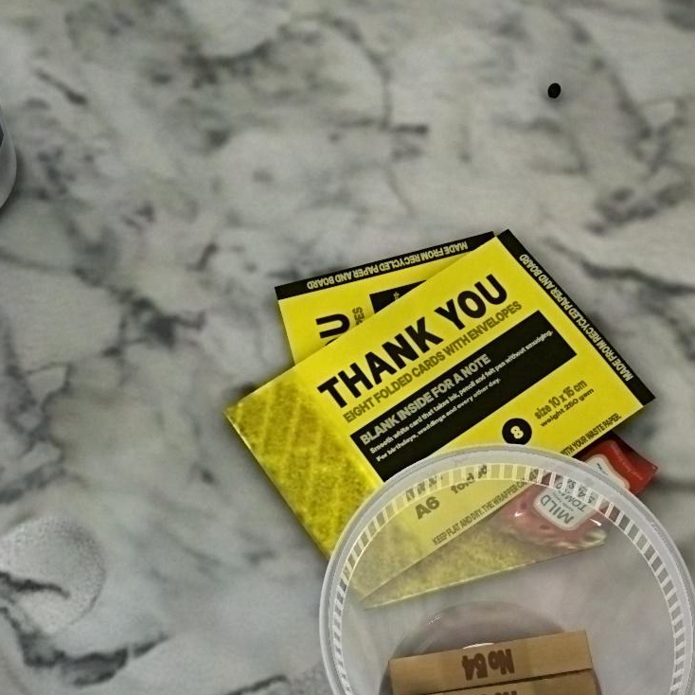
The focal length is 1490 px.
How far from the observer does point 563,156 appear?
0.684 metres

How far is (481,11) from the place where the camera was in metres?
0.720

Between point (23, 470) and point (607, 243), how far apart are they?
0.273 metres

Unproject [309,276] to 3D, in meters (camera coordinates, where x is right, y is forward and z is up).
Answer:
(-0.017, 0.664, 0.031)

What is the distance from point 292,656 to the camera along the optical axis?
1.944ft

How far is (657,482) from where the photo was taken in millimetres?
616

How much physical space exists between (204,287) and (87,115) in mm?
110

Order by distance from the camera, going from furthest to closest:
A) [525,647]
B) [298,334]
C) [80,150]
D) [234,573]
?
[80,150] → [298,334] → [234,573] → [525,647]

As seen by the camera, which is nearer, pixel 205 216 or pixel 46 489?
pixel 46 489

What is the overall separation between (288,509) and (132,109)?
0.215m

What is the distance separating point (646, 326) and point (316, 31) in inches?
8.51

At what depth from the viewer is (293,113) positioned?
2.300 ft

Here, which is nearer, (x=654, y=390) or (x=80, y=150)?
(x=654, y=390)

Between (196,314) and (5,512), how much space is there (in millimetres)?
118

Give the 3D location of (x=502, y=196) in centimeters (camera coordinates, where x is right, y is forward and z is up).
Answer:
(7.0, 67.7, 6.8)

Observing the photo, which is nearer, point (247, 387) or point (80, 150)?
point (247, 387)

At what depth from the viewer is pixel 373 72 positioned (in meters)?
0.709

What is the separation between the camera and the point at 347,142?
69.3cm

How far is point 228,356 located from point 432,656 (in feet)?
0.543

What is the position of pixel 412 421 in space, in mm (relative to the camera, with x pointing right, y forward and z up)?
(27, 627, -31)

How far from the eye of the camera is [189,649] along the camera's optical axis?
0.596 metres

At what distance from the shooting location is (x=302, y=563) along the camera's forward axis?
0.608 m

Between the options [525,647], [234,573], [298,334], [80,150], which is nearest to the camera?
[525,647]
